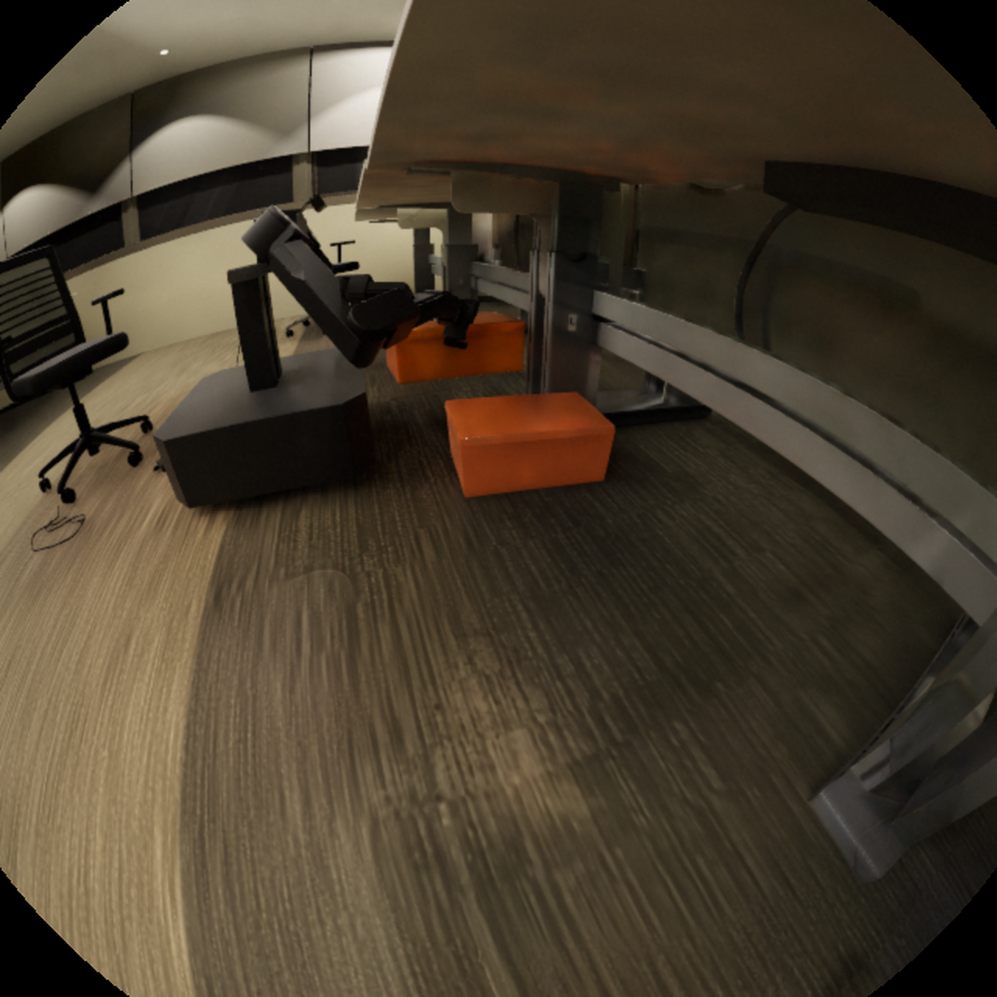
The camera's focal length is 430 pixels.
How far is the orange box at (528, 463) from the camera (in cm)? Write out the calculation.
Actual span ~ 41.9 cm
Endpoints: (452, 455), (605, 471)
Span in pixels = sqrt((605 - 452)**2 + (471 - 455)**2) = 154 px
Depth = focal length * actual span / span in pixels = 430 * 41.9 / 154 = 117.0 cm
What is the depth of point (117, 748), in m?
0.44
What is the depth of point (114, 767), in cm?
41.2
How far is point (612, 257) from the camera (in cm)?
119.5
